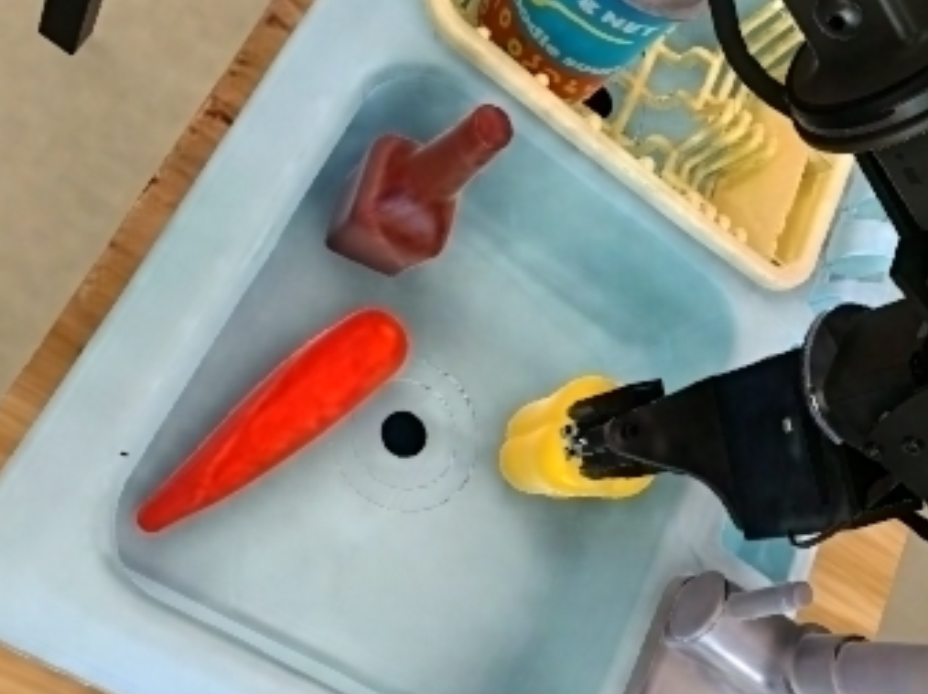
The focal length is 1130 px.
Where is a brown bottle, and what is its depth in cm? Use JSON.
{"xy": [372, 215], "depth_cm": 38.0}
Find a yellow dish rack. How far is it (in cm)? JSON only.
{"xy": [781, 215], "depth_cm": 45.4}
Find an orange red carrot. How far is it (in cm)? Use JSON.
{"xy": [358, 349], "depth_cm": 38.9}
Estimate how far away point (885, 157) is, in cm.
21.5
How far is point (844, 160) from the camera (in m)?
0.470
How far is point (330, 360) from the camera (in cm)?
38.4
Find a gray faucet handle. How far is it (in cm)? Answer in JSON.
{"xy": [687, 615], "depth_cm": 36.5}
